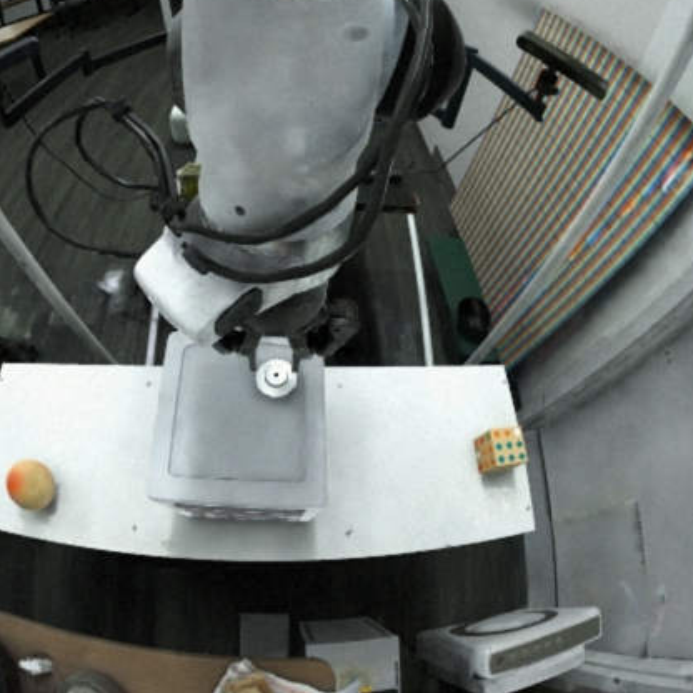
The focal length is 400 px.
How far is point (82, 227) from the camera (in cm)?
184.1
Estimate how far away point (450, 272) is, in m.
1.556
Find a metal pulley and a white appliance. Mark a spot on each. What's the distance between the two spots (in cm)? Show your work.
Metal pulley: at (279, 382), depth ≈ 41.5 cm
White appliance: at (518, 640), depth ≈ 69.1 cm
Difference across the image ≈ 89.2 cm
Depth difference = 69.1 − 41.5 = 27.6 cm
Total distance = √(difference across the image² + depth difference²) = √(89.2² + 27.6²) = 93.4 cm
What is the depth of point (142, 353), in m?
1.509
